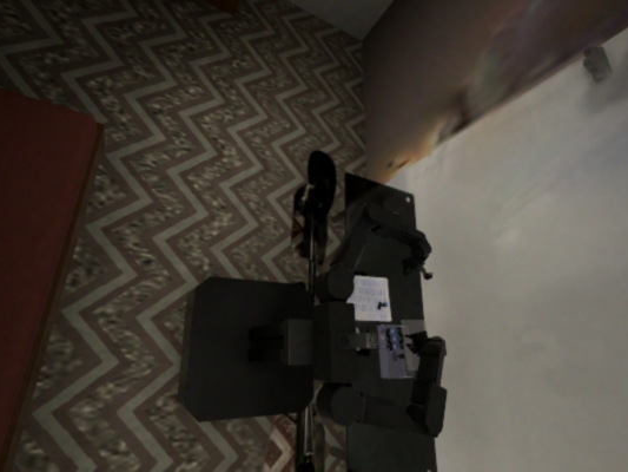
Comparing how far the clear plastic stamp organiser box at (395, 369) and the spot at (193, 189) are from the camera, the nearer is the clear plastic stamp organiser box at (395, 369).
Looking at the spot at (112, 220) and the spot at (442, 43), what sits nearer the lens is the spot at (112, 220).
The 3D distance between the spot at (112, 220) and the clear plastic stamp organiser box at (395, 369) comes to 155 cm.
